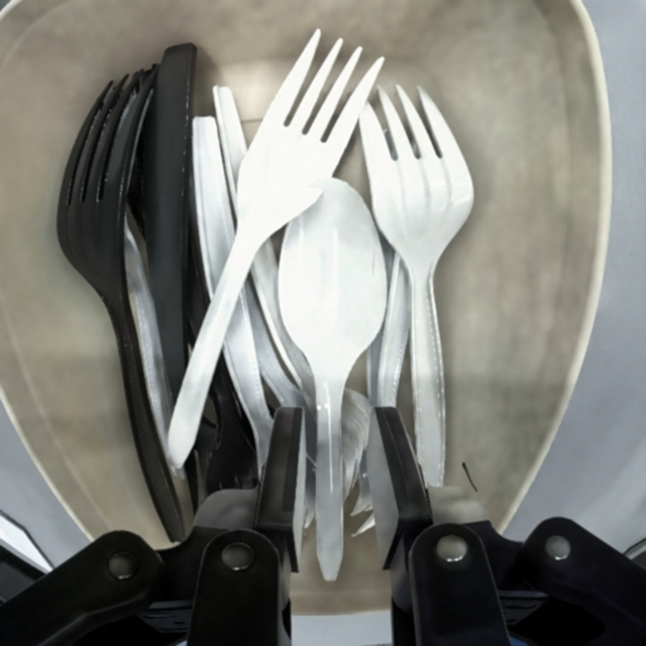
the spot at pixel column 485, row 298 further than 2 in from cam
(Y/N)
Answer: Y
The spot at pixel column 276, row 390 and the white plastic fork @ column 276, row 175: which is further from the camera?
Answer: the spot at pixel column 276, row 390
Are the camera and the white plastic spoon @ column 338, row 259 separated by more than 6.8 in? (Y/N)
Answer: N
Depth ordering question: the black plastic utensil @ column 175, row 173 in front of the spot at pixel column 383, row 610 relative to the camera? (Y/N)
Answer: Y
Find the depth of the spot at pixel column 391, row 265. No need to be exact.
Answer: 4 in
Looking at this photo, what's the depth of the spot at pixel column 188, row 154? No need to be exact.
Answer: 3 in
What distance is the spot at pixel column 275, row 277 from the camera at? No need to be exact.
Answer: 4 in
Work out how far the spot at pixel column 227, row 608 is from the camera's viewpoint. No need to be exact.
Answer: 1 in
